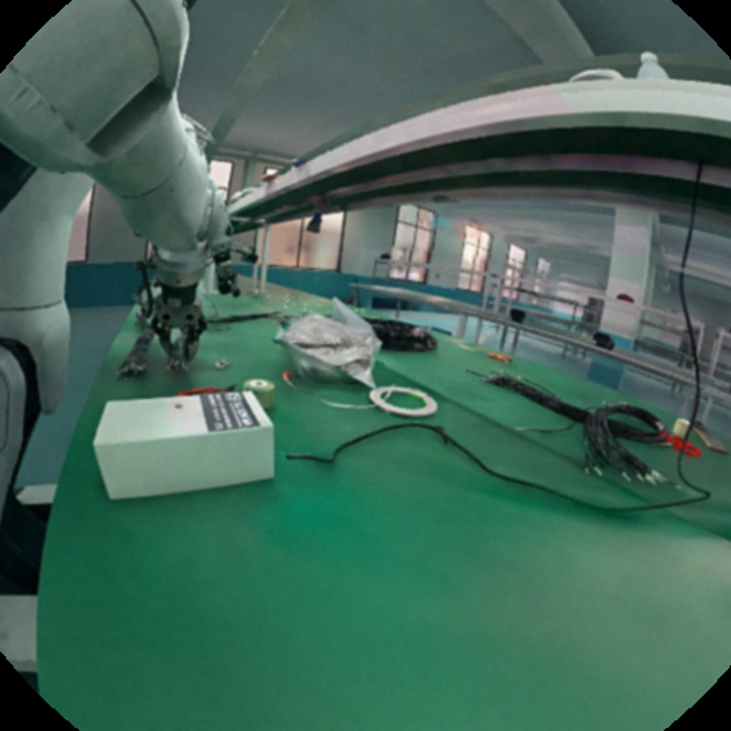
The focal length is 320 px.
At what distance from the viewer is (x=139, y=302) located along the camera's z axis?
0.383 metres

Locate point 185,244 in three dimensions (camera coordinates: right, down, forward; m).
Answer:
(-0.217, -0.144, 0.329)

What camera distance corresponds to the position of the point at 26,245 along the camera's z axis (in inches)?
10.19

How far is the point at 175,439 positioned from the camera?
23.9 cm

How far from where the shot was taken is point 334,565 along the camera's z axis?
8.41 inches

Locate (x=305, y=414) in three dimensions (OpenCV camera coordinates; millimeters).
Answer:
(-86, 71, 456)

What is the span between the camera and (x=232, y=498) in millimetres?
266

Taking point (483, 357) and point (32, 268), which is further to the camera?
point (483, 357)

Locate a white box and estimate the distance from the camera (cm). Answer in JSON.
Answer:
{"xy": [177, 442], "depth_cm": 24.1}

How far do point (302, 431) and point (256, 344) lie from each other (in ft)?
1.436

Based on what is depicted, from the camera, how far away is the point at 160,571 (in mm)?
168

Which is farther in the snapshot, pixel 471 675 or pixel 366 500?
pixel 366 500

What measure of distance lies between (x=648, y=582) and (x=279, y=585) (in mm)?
326

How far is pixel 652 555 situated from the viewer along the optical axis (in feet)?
0.654

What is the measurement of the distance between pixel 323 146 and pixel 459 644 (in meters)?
1.825

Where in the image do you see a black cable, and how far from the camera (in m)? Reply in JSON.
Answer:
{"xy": [306, 456], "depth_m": 0.319}

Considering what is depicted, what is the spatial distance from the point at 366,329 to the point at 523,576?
0.539 meters

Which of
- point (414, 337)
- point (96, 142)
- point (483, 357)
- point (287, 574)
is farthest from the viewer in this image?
point (483, 357)

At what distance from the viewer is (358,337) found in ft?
2.160
